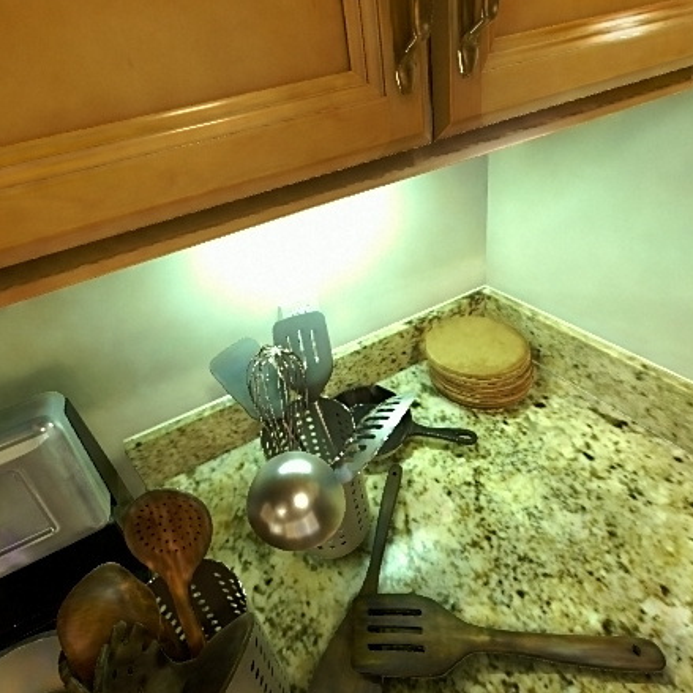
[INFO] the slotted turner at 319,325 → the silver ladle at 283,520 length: 24.0 cm
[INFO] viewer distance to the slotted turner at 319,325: 51.7 cm
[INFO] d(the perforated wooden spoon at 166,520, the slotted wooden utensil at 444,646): 31.5 cm
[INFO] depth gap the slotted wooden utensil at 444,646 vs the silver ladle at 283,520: 11.9 cm
